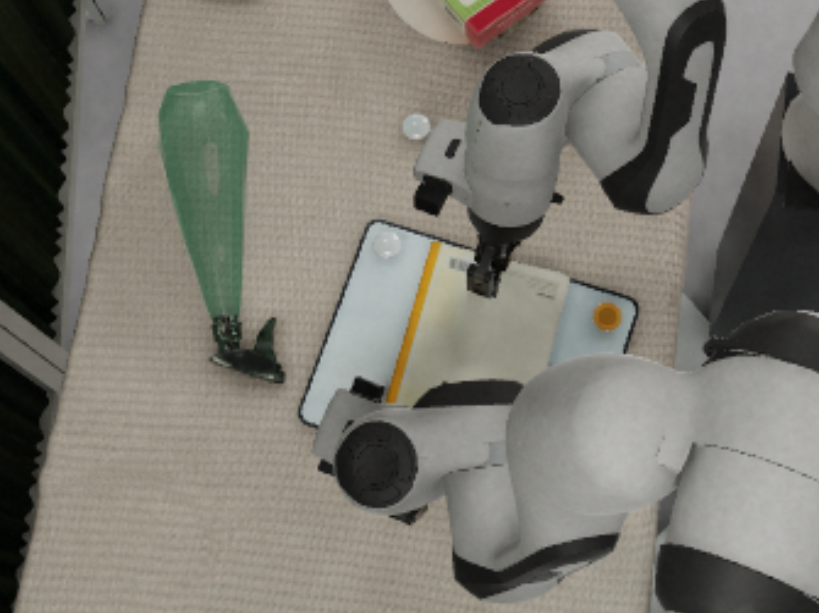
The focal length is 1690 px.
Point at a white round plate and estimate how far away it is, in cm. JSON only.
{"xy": [421, 10], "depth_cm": 184.6}
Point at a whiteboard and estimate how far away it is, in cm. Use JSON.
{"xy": [380, 284], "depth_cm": 175.5}
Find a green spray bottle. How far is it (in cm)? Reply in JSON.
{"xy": [221, 152], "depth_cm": 171.8}
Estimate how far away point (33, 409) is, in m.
2.267
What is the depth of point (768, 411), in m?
1.031
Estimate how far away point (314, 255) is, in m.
1.768
